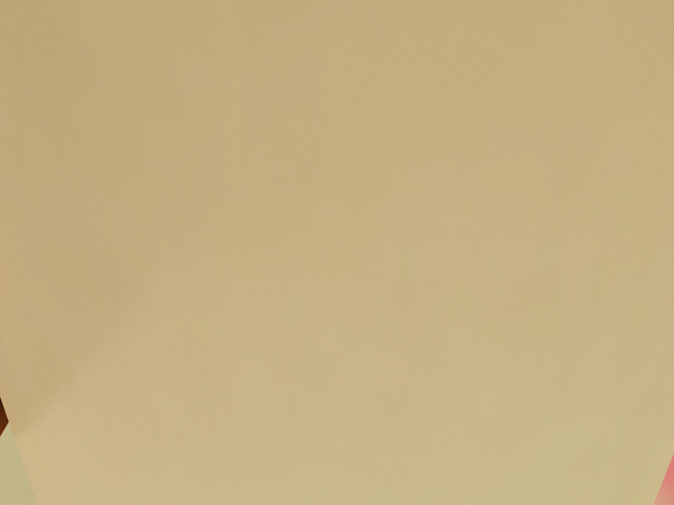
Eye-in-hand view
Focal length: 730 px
Prompt: How far back from the lens is the surface at (481, 239)?
a) 5.7 centimeters
b) 1.4 centimeters
c) 2.8 centimeters
d) 11.7 centimeters
Response: c) 2.8 centimeters

Prompt: Tell me the distance from the viewpoint to the surface at (554, 280).
a) 3.0 centimeters
b) 1.4 centimeters
Response: a) 3.0 centimeters

Prompt: What is the distance between the camera and the surface at (303, 380)?
a) 3.1 centimeters
b) 1.7 centimeters
Response: a) 3.1 centimeters

